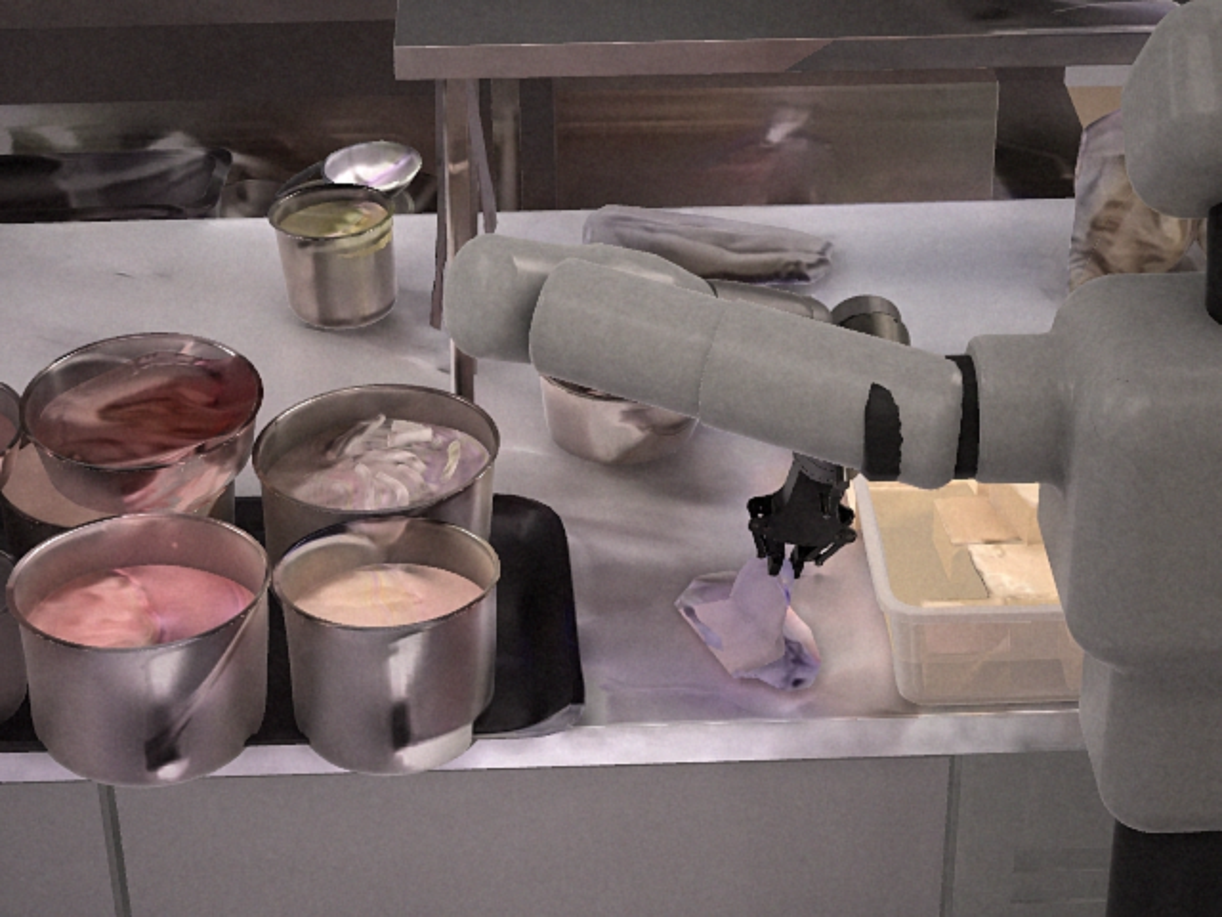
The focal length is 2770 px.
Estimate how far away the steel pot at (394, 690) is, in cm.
232.3
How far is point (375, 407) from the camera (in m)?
2.409
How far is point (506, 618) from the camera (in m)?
2.348
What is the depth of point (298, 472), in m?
2.352
